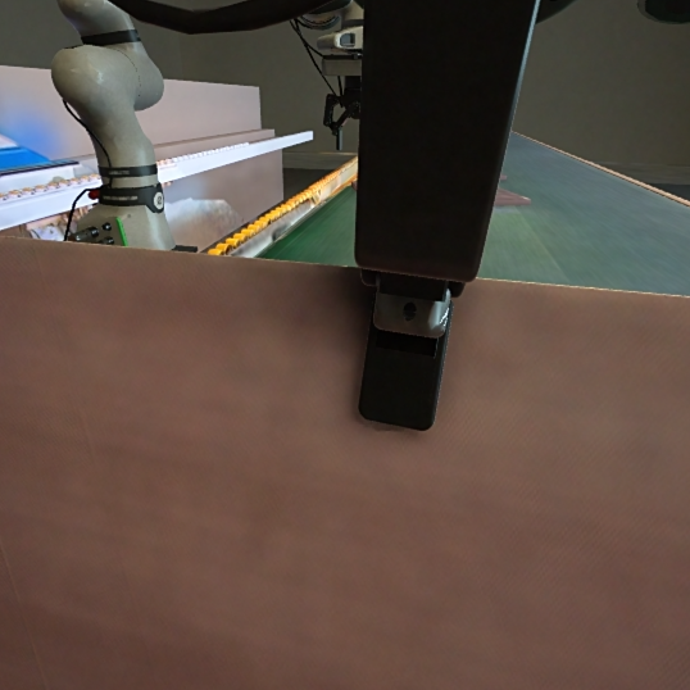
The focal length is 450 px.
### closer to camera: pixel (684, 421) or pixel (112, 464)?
I'd say pixel (684, 421).

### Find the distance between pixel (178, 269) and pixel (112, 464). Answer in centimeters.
I get 7.1cm.

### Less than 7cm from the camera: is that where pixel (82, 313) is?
No.

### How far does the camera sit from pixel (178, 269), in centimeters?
Somewhere near 14.2cm.

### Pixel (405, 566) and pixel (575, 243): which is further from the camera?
That would be pixel (575, 243).

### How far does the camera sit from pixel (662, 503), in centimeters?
Its depth is about 12.6cm.

